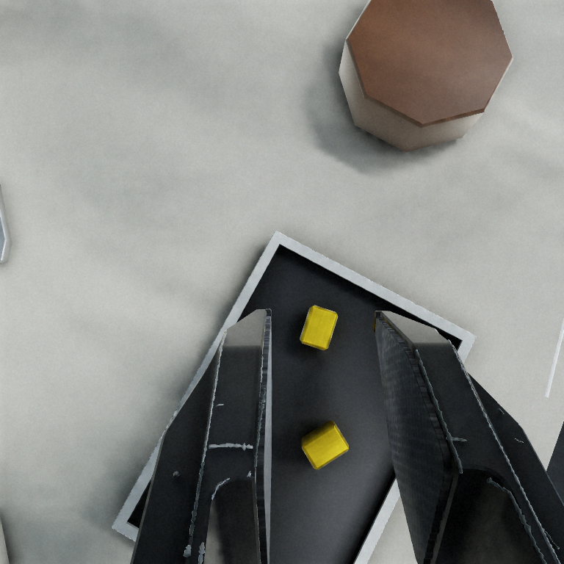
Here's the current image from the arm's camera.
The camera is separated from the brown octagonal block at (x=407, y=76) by 12.5 centimeters.
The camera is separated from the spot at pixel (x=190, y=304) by 13.6 centimeters.
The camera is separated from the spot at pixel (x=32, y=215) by 14.0 centimeters.
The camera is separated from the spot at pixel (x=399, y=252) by 13.8 centimeters.
